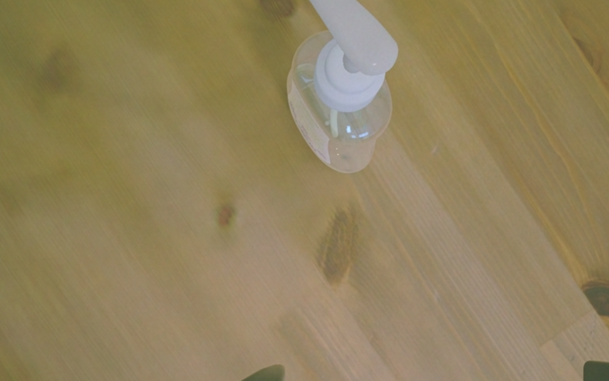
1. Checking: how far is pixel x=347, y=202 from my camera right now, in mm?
338
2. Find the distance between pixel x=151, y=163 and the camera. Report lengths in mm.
336
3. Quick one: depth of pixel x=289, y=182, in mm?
337
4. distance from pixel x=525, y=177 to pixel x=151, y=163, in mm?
255
